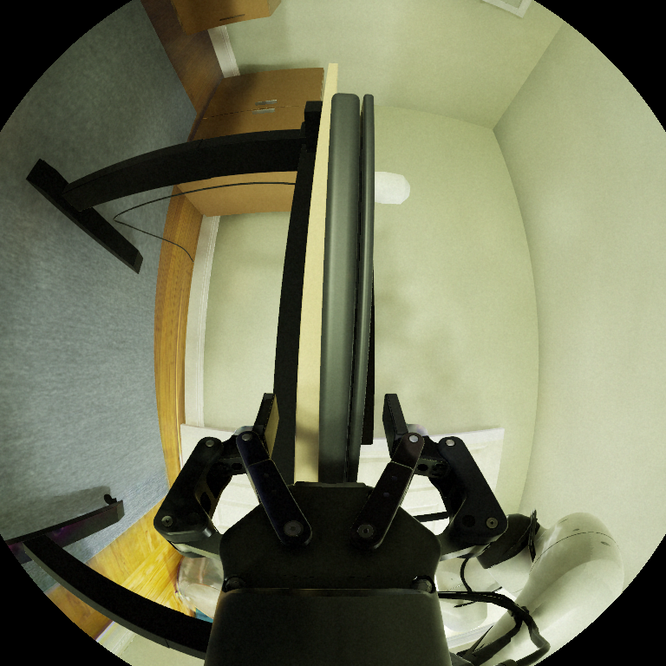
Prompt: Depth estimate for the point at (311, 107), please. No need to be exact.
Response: 35 cm.

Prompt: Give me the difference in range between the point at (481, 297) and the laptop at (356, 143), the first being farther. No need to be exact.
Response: 148 cm.

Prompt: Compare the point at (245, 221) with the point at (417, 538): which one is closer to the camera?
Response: The point at (417, 538).

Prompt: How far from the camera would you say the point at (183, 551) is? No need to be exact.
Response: 7 cm.

